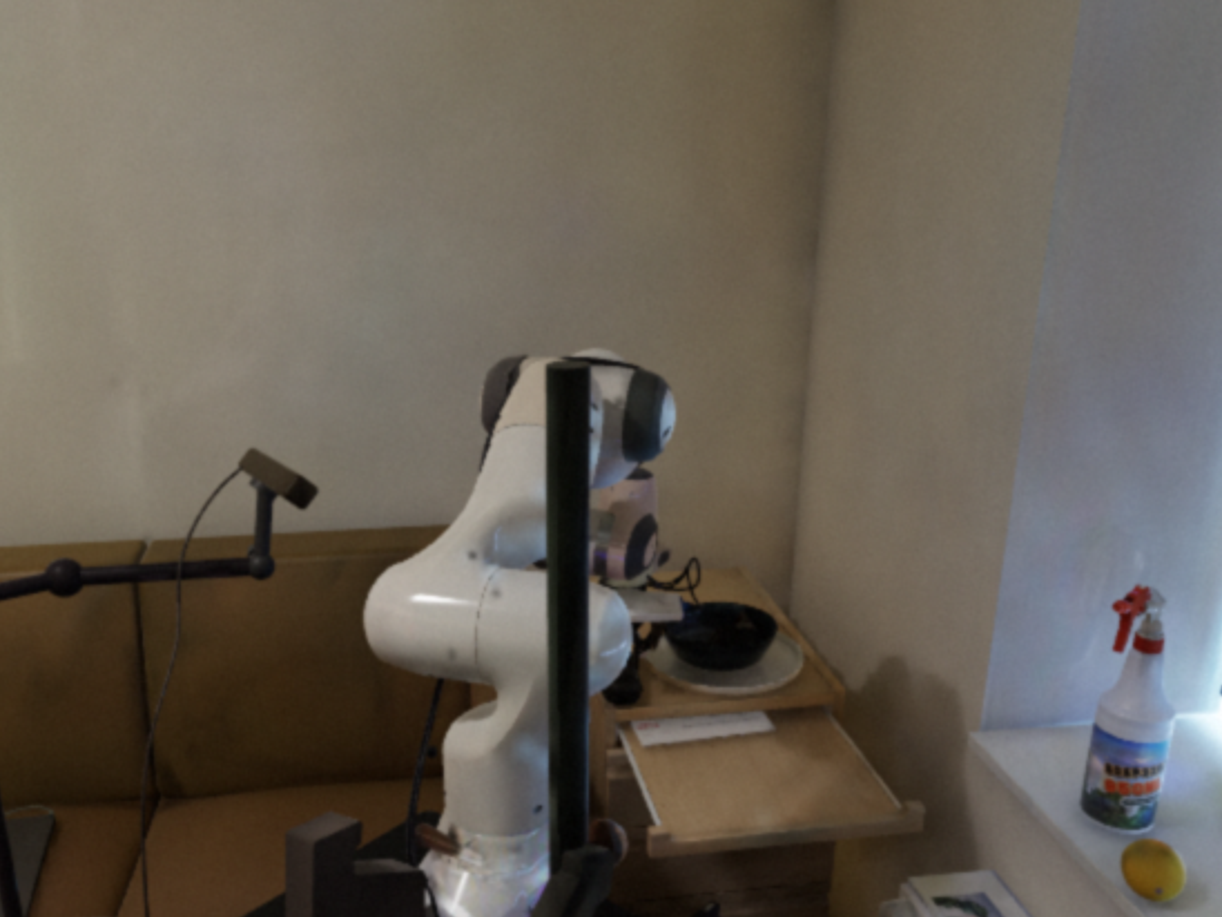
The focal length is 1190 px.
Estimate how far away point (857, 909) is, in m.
2.176
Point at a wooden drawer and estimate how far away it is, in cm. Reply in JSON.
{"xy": [819, 766], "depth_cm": 175.0}
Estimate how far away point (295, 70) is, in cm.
198.6
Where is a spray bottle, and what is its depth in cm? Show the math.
Position in the image: (1111, 775)
Edge pixels: (1112, 831), (1147, 653)
Size in pixels = √((1147 − 1112)² + (831 − 653)²) = 181 px
Real size ≈ 22.8 cm
Distance from the camera = focal length × real size ÷ size in pixels = 1190 × 22.8 ÷ 181 = 149.9 cm
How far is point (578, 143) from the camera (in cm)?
209.3
